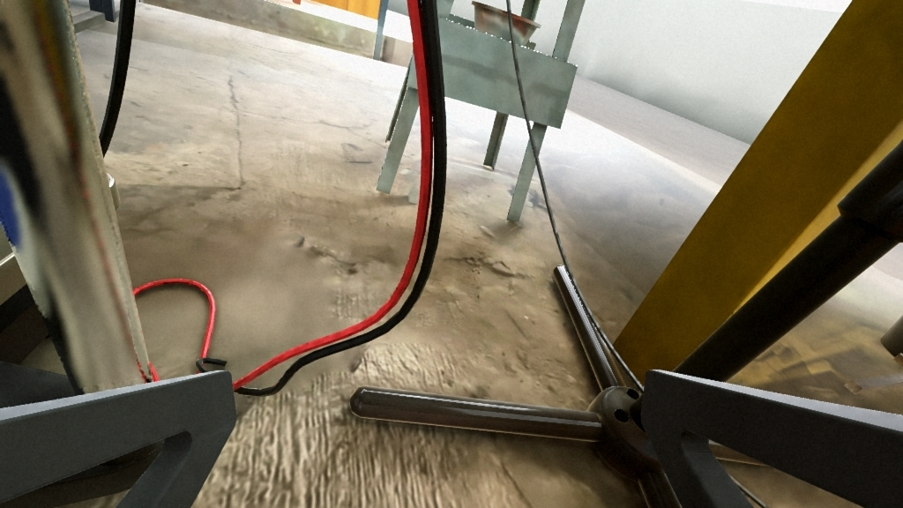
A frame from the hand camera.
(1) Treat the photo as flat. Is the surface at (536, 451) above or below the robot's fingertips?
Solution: below
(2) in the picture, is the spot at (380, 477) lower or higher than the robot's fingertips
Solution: lower
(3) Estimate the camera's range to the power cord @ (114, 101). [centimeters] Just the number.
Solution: 21.4
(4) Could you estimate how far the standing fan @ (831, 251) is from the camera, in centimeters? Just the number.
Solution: 27.5
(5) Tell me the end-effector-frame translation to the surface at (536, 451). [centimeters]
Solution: right by 10.1, then down by 25.2, then forward by 28.2
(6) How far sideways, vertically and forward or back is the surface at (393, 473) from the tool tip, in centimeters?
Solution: left by 5.3, then down by 22.8, then forward by 22.3
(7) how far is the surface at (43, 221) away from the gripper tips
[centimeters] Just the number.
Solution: 17.6
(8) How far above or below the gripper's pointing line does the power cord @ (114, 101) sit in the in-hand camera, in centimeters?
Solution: up by 9.8
